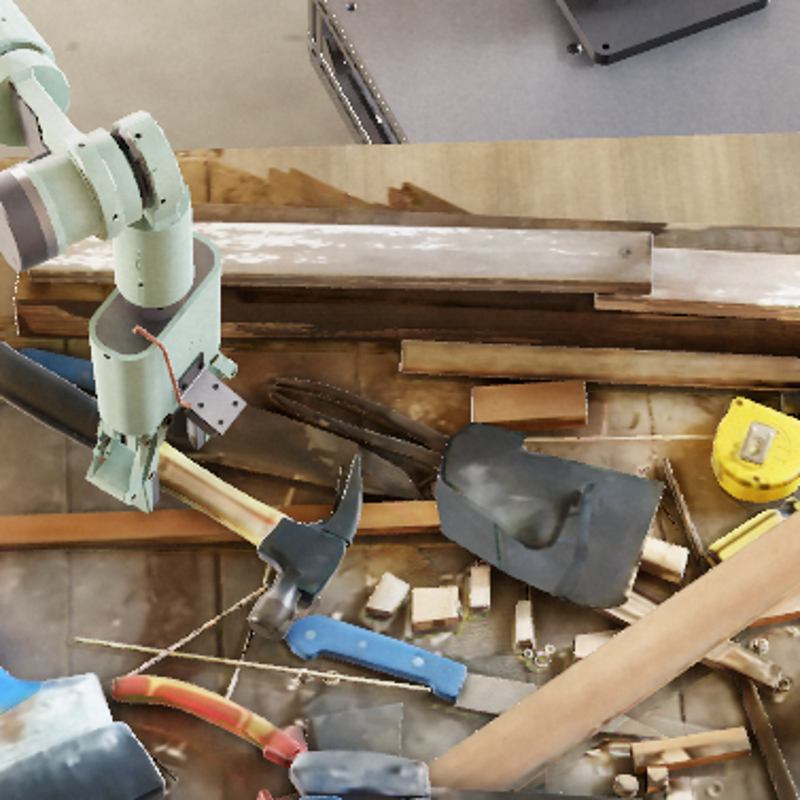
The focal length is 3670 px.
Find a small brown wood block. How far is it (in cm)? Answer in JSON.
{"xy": [542, 408], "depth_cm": 237.4}
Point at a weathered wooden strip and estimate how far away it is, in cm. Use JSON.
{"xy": [601, 272], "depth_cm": 235.3}
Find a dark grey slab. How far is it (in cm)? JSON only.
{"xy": [544, 546], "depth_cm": 231.6}
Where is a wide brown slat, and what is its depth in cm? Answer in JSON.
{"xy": [590, 705], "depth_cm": 225.4}
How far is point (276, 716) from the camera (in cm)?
227.5
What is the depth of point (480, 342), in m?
2.413
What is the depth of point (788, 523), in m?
2.313
